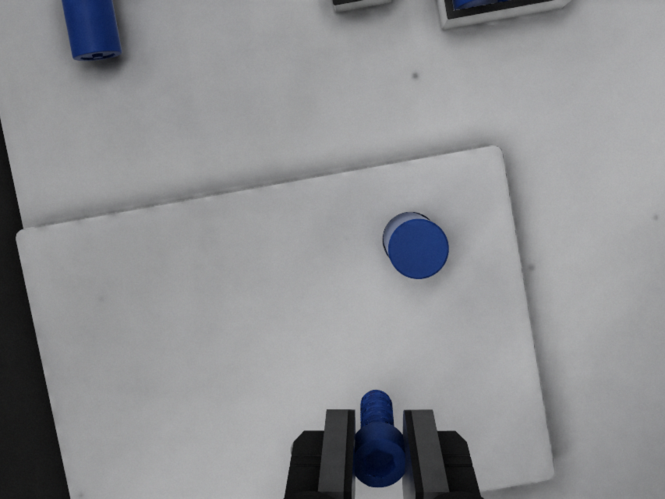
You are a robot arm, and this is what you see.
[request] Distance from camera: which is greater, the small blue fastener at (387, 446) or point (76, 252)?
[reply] point (76, 252)
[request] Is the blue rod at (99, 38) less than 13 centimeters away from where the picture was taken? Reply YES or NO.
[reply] NO
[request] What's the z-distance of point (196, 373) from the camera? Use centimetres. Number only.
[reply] 27.6
